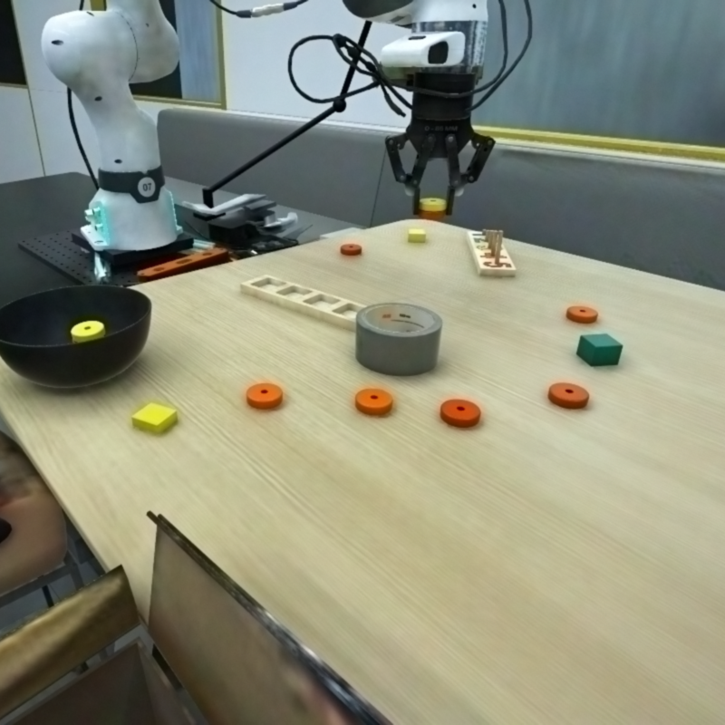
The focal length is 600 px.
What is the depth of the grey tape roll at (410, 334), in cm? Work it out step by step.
Real size ≈ 9.2 cm
Edge pixels: (355, 339), (440, 339)
Size in pixels = 440 - 355 = 85 px
Depth = focal length · real size / size in pixels = 600 · 9.2 / 85 = 64.9 cm
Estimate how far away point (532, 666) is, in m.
0.345
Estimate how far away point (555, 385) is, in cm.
60.8
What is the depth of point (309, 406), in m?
0.599
